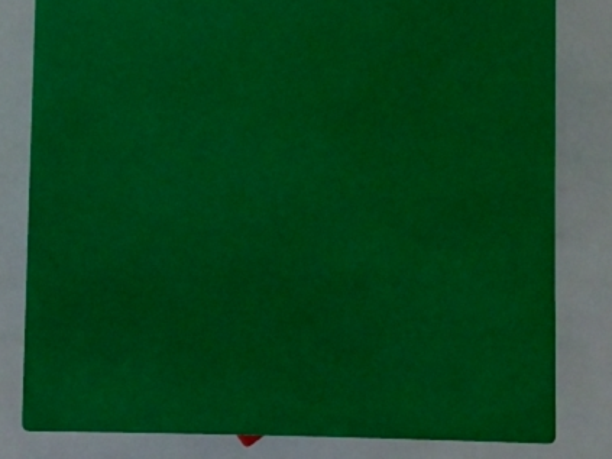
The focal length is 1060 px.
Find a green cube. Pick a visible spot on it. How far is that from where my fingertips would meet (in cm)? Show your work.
Where the fingertips would meet: at (294, 255), depth ≈ 10.9 cm
Green cube: at (242, 74), depth ≈ 10.0 cm
Ahead = object depth − fingertip depth = 10.0 − 10.9 = -0.9 cm
Right of the fingertips ≈ -0.5 cm
Down from the fingertips ≈ -1.8 cm
Straight-line distance = √(ahead² + right² + down²) = √((-0.9)² + (-0.5)² + (-1.8)²) = 2.1 cm
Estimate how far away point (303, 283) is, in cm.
9.9
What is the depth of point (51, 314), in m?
0.099
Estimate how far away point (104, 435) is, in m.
0.246
